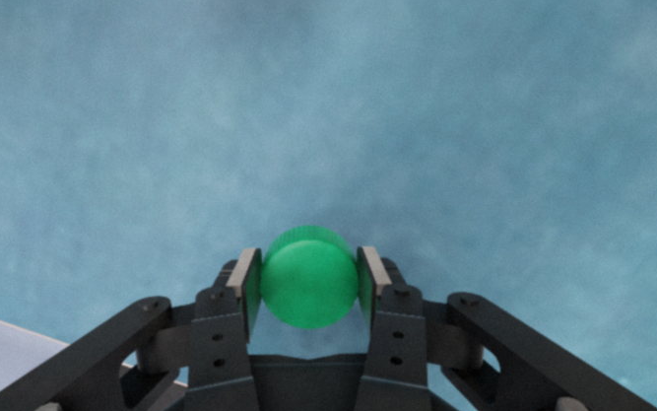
Which is closer to the camera if you compare the point at (x=479, y=227) and the green cap seen at (x=292, y=271)? Answer in JSON. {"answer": "green cap seen at (x=292, y=271)"}
Find the distance between the point at (x=300, y=218) and the camera. Give it in cm. Round it. Answer in JSON. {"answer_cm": 25}
From this vantage point, how far off is the point at (x=608, y=369)? Give it in cm. Round it. Answer in JSON. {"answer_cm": 29}
Which sits further from the lens, the point at (x=265, y=275) or the point at (x=92, y=321)? Answer in JSON. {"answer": "point at (x=92, y=321)"}
Estimate the camera's range to the point at (x=56, y=184). Give it in cm. Round it. Answer in JSON. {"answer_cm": 23}
Depth of the point at (x=194, y=235) from the viewer? Give it in cm. Round it. Answer in JSON. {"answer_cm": 25}
how far is it the point at (x=265, y=275) to the green cap seen at (x=292, y=271)
Give it in cm. Round it. Answer in JSON. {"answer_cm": 1}
